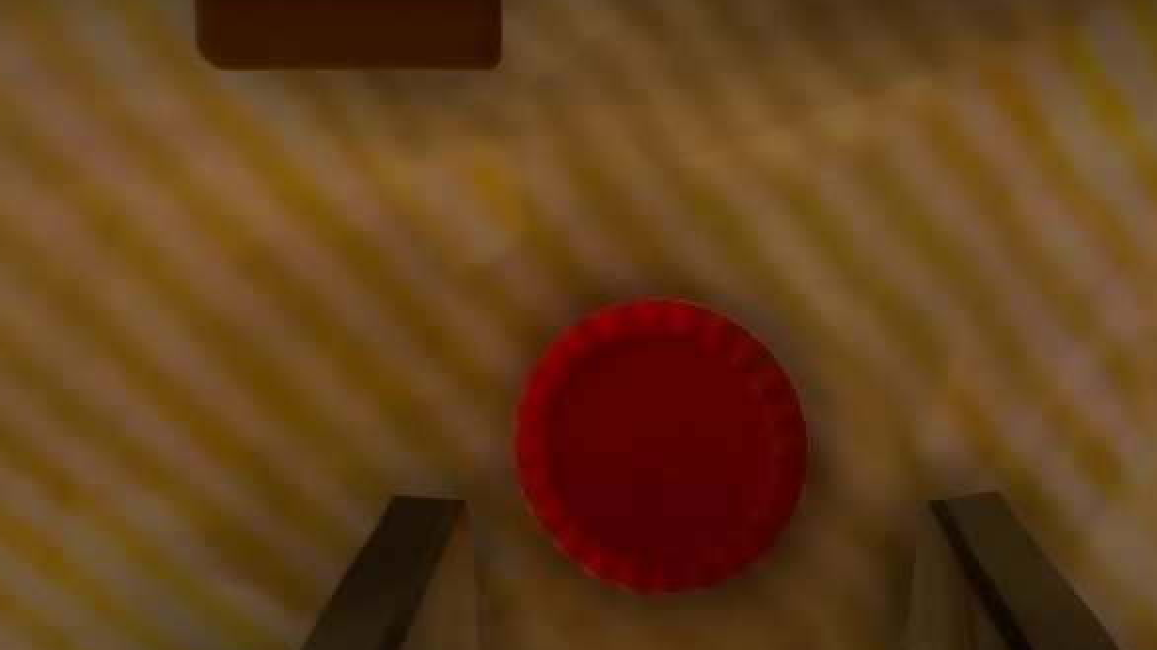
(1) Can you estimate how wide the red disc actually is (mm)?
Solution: 32 millimeters.
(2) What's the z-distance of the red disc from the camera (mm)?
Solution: 116 millimeters.
